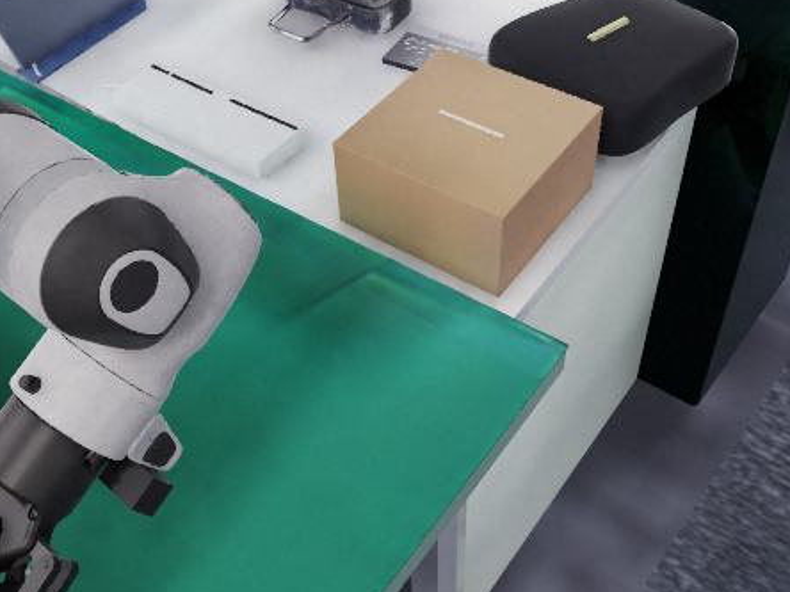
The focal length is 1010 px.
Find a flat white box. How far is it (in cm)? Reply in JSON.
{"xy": [274, 143], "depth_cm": 123.4}
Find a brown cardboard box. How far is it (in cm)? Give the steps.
Location: (449, 205)
Edges: (366, 113), (570, 212)
Span in the image = √((570 - 366)² + (212 - 113)²) = 227 px
Physical span ≈ 25.1 cm
Depth = focal length · physical span / span in the image = 1010 · 25.1 / 227 = 111.7 cm
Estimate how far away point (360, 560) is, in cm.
84.6
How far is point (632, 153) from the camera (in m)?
1.21
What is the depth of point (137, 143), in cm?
127.5
